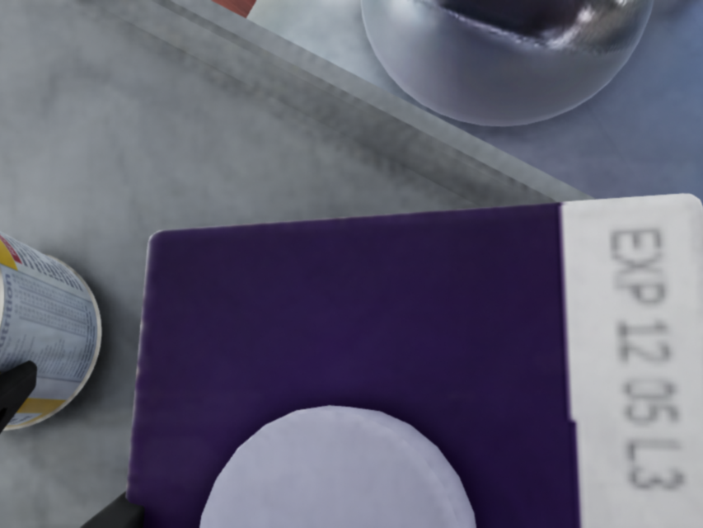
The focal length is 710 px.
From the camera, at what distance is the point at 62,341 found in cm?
26.4

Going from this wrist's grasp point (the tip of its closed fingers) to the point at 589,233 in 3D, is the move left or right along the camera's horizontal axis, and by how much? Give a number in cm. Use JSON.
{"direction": "right", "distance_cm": 2.3}

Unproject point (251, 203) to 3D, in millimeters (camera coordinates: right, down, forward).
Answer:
(-44, -27, 316)

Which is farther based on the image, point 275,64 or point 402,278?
point 275,64

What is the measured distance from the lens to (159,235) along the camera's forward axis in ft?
0.35

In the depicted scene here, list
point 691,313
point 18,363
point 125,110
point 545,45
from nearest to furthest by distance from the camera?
point 691,313
point 18,363
point 125,110
point 545,45

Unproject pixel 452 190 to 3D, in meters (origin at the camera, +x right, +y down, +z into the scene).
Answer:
(0.044, -0.032, 0.310)

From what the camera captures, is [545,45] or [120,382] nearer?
[120,382]

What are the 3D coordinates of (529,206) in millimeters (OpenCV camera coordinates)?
(23, -7, 90)

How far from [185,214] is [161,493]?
0.23 meters

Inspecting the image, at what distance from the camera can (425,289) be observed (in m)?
0.09

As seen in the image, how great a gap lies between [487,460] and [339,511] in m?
0.02

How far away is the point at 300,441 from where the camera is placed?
0.268ft

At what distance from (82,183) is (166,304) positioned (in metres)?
0.24

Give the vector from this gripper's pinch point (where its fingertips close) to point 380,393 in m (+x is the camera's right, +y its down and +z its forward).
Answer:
(-0.003, -0.020, -0.024)

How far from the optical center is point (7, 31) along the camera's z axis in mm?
336

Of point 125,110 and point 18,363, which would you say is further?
point 125,110

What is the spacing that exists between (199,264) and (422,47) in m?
0.36

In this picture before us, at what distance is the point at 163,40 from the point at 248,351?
0.27 m

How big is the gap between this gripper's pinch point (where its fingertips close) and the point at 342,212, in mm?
209

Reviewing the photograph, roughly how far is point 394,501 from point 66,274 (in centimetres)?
24.2

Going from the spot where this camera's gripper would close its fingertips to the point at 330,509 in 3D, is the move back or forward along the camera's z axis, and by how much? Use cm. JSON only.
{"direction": "back", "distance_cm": 3.5}

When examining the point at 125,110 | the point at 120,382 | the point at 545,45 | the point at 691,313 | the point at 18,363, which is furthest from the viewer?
the point at 545,45

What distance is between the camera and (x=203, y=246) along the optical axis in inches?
4.05

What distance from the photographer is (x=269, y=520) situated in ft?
0.26

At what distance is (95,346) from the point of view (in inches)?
11.67

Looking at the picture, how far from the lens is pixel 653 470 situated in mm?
78
